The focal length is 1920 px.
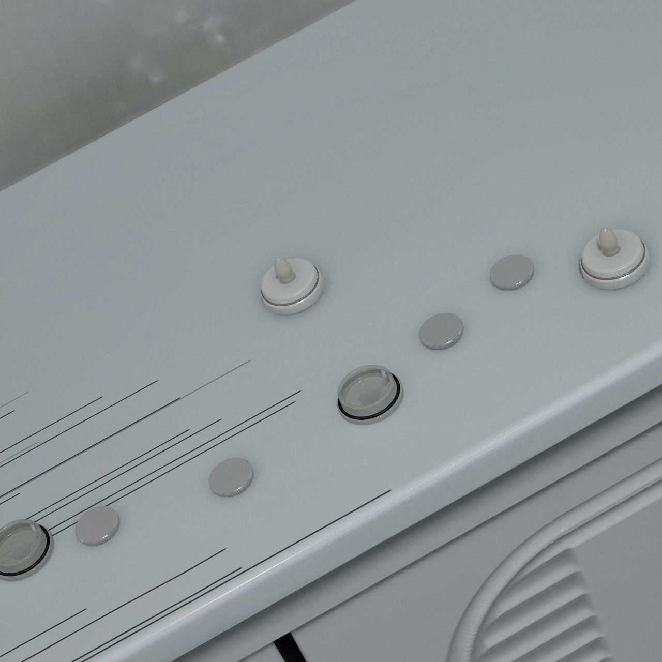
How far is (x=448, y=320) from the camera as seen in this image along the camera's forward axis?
2.762 ft

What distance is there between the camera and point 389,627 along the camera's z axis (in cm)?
88.1

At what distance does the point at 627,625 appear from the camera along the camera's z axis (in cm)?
95.2

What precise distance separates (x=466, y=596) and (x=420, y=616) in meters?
0.02

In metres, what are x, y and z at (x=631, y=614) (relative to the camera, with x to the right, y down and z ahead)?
(0.148, 0.140, 0.948)

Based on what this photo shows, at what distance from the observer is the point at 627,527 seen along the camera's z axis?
90.7 centimetres

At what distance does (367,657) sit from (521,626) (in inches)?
3.26

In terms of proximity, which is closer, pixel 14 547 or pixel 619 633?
pixel 14 547

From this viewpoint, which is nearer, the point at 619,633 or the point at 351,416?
the point at 351,416

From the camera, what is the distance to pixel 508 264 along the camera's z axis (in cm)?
85.4

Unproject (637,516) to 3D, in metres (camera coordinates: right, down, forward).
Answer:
(0.145, 0.087, 0.905)

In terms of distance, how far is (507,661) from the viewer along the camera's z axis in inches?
36.74

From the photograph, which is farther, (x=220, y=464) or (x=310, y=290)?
(x=310, y=290)

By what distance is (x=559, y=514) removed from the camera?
2.894 feet

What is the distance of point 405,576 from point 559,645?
0.12 metres

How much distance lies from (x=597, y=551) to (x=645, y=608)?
0.06 meters

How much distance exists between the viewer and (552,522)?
888 millimetres
